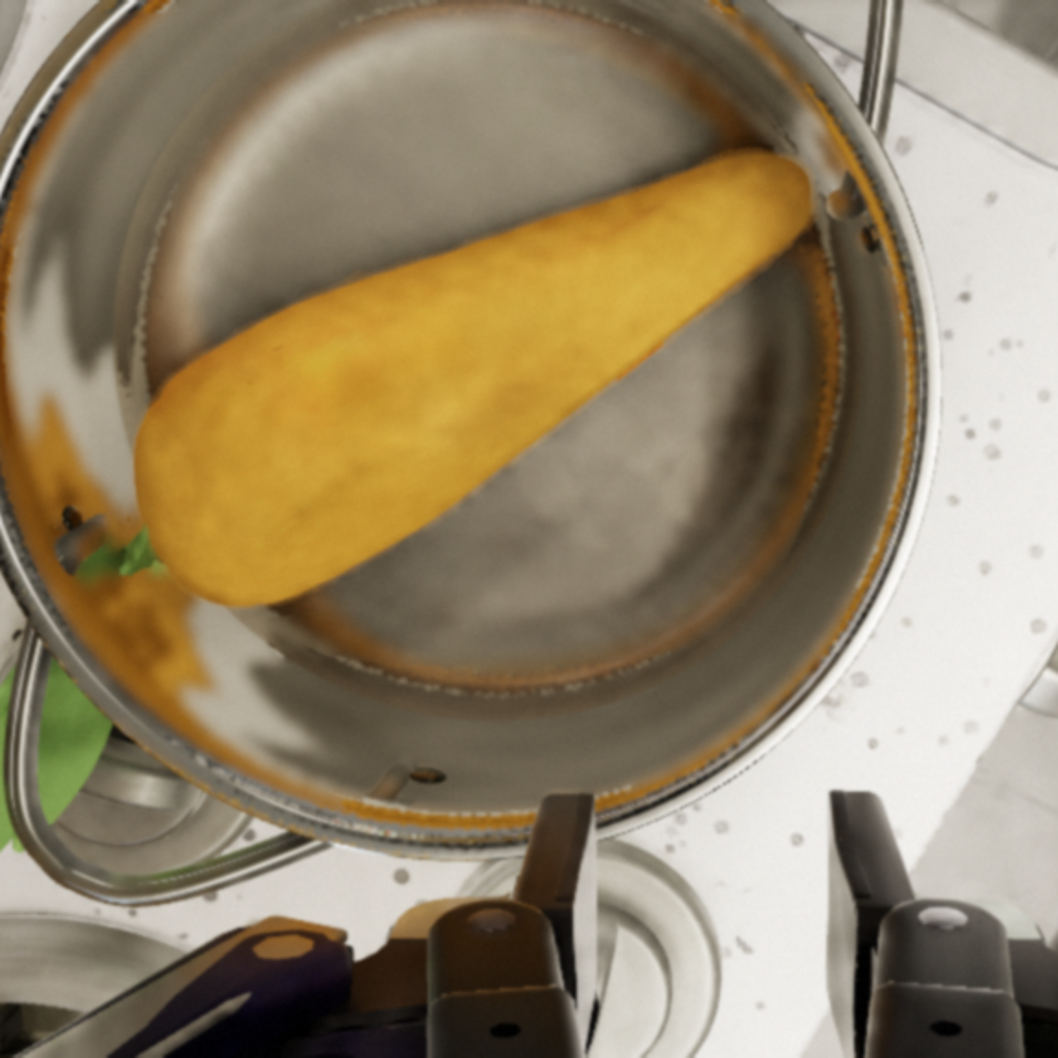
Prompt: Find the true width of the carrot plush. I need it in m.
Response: It's about 0.034 meters across.

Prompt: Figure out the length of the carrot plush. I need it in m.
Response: It's about 0.116 meters long.

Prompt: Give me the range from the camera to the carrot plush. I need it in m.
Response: Around 0.232 meters.

